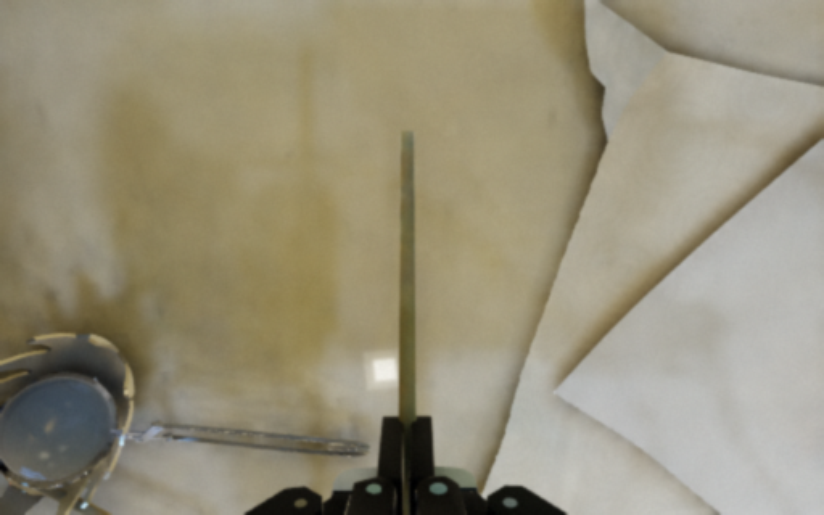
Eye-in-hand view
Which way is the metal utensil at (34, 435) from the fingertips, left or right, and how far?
Left 14.2 centimetres
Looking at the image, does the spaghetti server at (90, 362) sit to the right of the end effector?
No
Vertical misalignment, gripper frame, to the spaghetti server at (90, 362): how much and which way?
Up 0.5 centimetres
